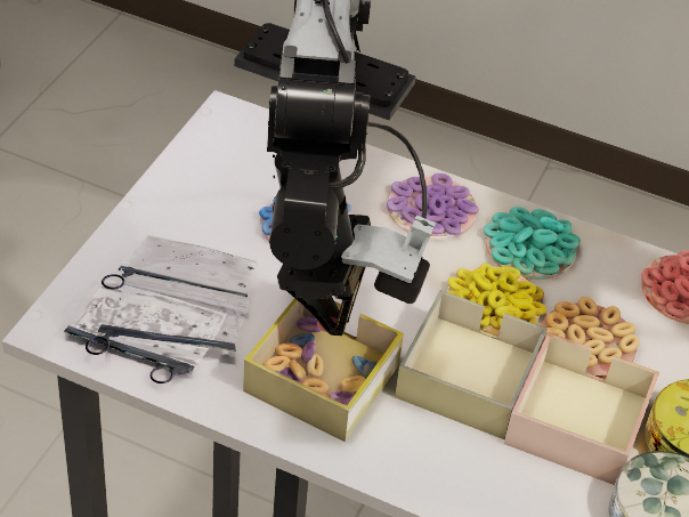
How far away from the viewer does the clear star zip pouch seen at 164,258 sit (m)? Round it. Answer: around 1.5 m
More than 2 m between the camera and the leaf print coaster seen at 657,479? Answer: no
Not the pixel distance, the real one: how far is the clear star zip pouch seen at 164,258 from the grey box seen at 494,371 (m)? Round it. Answer: around 0.4 m
From where this photo was taken, how far away is the grey box seen at 494,371 (m)? Round it. Answer: around 1.5 m
what depth is the pink box seen at 577,406 at
[m] Round it. Answer: around 1.4 m
Looking at this photo, what's the depth of point 286,374 (m)? Round it. Answer: around 1.4 m
